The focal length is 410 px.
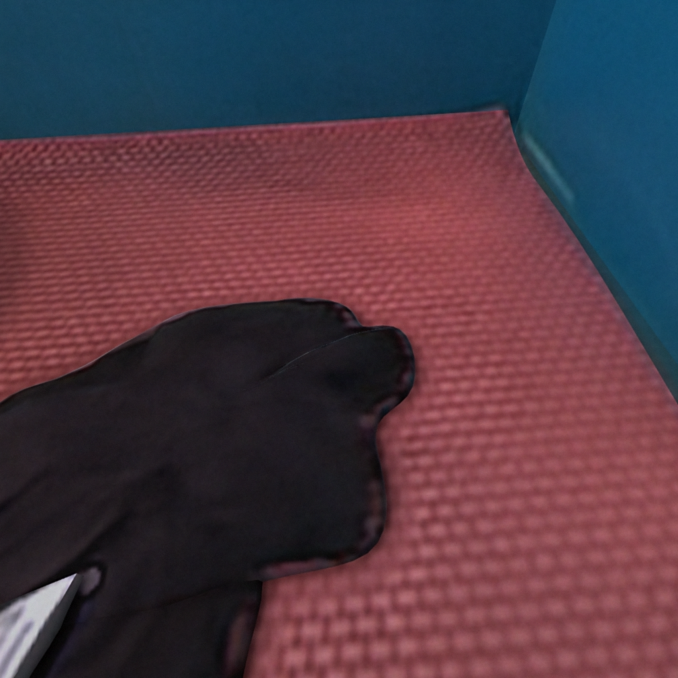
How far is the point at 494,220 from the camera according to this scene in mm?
293

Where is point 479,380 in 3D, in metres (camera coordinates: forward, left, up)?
(0.210, -0.072, -0.021)

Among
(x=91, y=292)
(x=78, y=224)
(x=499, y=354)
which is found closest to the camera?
(x=499, y=354)

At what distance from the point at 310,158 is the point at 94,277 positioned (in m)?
0.190

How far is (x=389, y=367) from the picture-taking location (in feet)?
0.666

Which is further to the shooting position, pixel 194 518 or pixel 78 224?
pixel 78 224

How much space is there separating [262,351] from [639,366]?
0.639ft

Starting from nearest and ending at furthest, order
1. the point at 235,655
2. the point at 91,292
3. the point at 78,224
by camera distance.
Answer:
the point at 235,655
the point at 91,292
the point at 78,224

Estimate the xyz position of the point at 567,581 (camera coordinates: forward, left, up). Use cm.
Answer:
(15.5, -8.6, -9.1)

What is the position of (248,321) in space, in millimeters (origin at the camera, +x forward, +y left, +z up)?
(220, 49, 9)

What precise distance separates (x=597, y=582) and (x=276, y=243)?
0.819 ft

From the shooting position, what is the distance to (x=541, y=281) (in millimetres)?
253

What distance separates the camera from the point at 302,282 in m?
0.260

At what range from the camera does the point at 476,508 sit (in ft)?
0.561

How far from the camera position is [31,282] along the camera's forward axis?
26.8 cm

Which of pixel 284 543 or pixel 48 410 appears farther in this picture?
pixel 48 410

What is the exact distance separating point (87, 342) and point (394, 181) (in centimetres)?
24.7

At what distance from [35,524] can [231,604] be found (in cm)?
8.6

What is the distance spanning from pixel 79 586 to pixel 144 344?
4.49 inches

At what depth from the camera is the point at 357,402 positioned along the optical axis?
0.193 m

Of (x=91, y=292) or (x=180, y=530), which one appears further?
(x=91, y=292)

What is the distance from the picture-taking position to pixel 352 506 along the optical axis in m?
0.161

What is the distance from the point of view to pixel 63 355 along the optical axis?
230 millimetres
